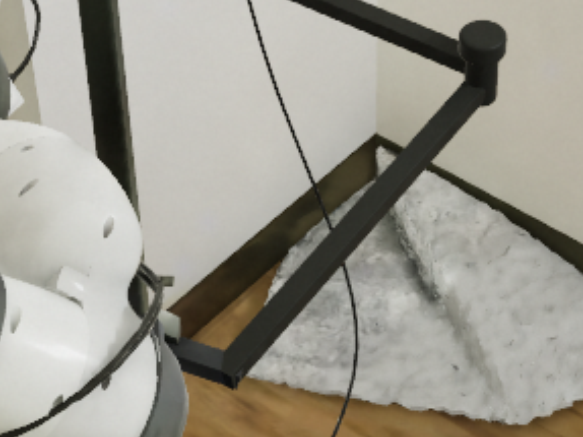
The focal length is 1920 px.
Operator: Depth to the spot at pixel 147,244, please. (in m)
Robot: 2.92
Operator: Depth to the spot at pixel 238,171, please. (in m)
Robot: 3.03
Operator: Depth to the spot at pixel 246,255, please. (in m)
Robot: 3.16
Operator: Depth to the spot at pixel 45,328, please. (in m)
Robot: 1.23
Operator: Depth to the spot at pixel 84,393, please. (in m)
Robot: 1.24
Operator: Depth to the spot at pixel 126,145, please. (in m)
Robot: 1.55
